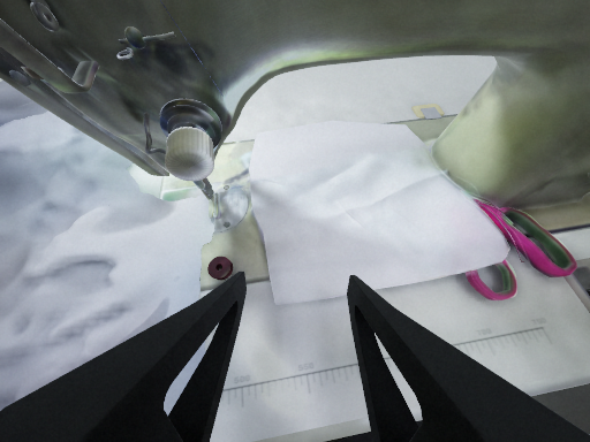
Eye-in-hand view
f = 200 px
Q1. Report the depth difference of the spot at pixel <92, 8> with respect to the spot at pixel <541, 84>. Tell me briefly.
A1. Close to -59 mm.

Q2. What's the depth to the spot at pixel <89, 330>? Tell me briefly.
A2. 153 mm or so.

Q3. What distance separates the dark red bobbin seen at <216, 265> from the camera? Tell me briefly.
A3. About 181 mm.

